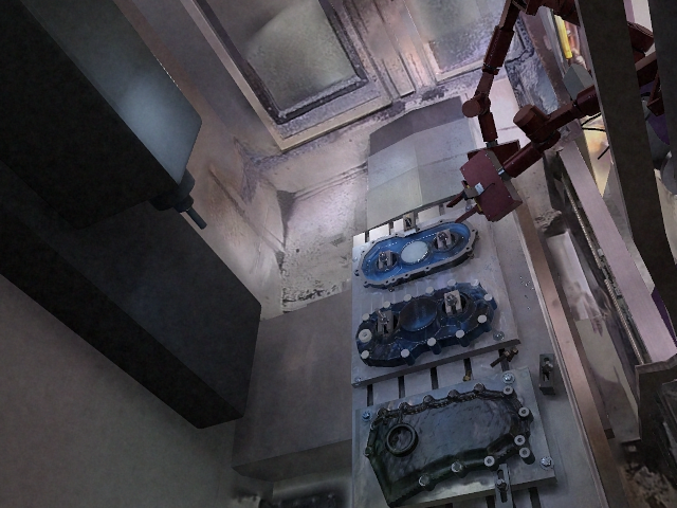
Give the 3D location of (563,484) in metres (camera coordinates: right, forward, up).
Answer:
(0.500, 1.307, -0.512)

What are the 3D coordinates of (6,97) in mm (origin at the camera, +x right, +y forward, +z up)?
(-743, 1316, 349)

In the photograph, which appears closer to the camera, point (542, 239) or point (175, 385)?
point (175, 385)

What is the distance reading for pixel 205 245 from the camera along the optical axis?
7.082 ft

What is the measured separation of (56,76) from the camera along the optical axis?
1.278m

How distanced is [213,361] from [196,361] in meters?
0.092

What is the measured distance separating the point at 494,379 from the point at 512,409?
0.123 m

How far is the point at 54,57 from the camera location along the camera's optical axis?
1248 mm

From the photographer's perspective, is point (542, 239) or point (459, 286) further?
point (542, 239)

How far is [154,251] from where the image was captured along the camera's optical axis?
1872 millimetres

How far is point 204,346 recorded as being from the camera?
1.947 m

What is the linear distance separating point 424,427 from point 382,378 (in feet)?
0.884

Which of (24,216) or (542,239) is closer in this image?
(24,216)

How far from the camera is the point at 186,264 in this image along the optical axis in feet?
6.590

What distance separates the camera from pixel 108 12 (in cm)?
143.5

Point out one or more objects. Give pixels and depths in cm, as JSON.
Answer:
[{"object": "dark blue casting", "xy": [413, 319], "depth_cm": 170.9}, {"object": "dark clamp", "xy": [550, 387], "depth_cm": 143.6}]

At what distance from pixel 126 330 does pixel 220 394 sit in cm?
40.6

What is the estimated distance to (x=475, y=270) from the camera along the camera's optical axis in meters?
1.822
